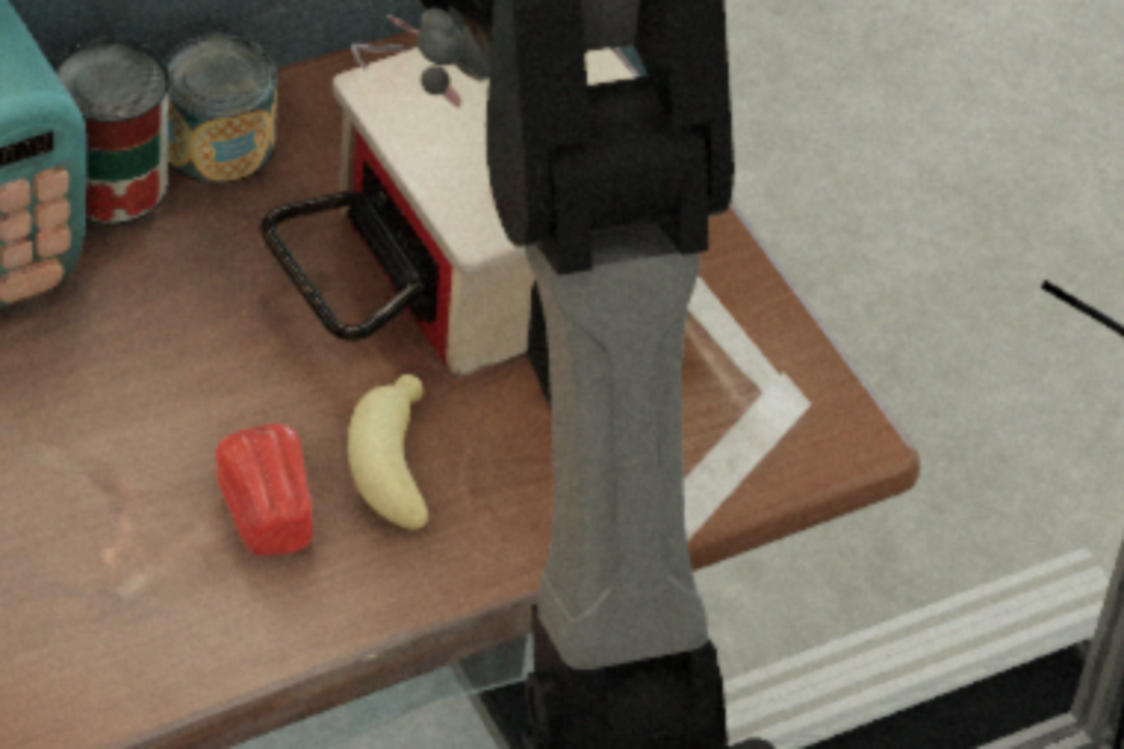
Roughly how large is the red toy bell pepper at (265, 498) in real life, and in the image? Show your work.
True size ≈ 6.4 cm
Edges: (253, 428), (275, 553)
Apparent size = √((275 - 253)² + (553 - 428)²) = 127 px
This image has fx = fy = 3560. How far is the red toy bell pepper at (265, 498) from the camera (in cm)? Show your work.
Distance = focal length × true size / apparent size = 3560 × 6.4 / 127 = 179.4 cm
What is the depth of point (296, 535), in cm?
179.3
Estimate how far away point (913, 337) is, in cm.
282.5
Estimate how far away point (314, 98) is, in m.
2.042
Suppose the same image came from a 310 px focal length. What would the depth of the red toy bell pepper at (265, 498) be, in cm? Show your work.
Distance = focal length × true size / apparent size = 310 × 6.4 / 127 = 15.6 cm
